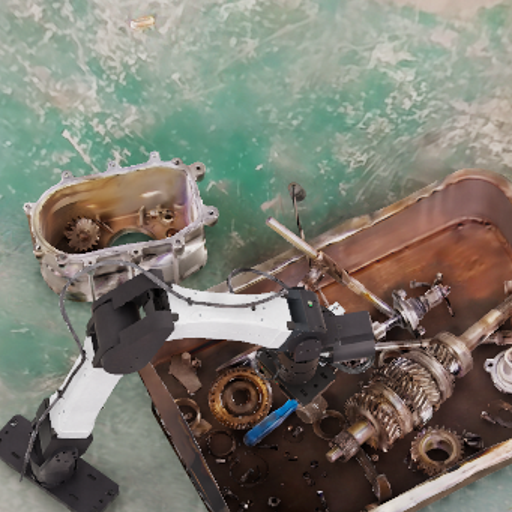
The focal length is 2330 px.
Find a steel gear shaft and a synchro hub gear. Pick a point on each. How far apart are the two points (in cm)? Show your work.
Steel gear shaft: at (409, 380), depth ≈ 332.5 cm
Synchro hub gear: at (260, 394), depth ≈ 338.8 cm
Gap in the image plane ≈ 21.0 cm
Depth gap = 338.8 − 332.5 = 6.3 cm
Total distance = √(gap in the image plane² + depth gap²) = √(21.0² + 6.3²) = 21.9 cm
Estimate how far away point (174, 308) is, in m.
3.02
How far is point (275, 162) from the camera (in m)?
3.64
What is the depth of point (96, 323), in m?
3.07
